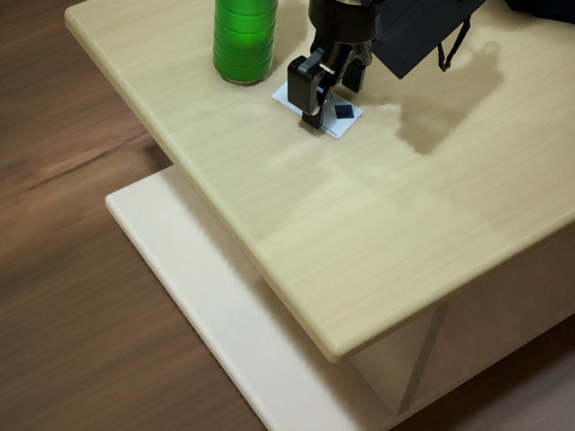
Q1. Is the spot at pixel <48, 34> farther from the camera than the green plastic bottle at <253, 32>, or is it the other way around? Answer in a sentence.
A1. Measured from the camera, the farther of the spot at pixel <48, 34> and the green plastic bottle at <253, 32> is the spot at pixel <48, 34>.

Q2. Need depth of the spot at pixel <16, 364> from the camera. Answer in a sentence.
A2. The distance from the camera to the spot at pixel <16, 364> is 141.3 cm.

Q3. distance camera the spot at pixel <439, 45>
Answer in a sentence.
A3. From the viewpoint of this photo, the spot at pixel <439, 45> is 108.1 cm away.

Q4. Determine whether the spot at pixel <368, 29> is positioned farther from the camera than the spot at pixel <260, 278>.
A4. No.

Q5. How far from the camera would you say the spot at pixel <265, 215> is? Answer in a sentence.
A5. The distance from the camera to the spot at pixel <265, 215> is 103.6 cm.

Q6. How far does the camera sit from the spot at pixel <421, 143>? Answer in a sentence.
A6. In this image, the depth of the spot at pixel <421, 143> is roughly 110.8 cm.

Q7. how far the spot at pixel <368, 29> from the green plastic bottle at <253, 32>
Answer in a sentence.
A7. In the real scene, the spot at pixel <368, 29> and the green plastic bottle at <253, 32> are separated by 13.6 cm, point to point.

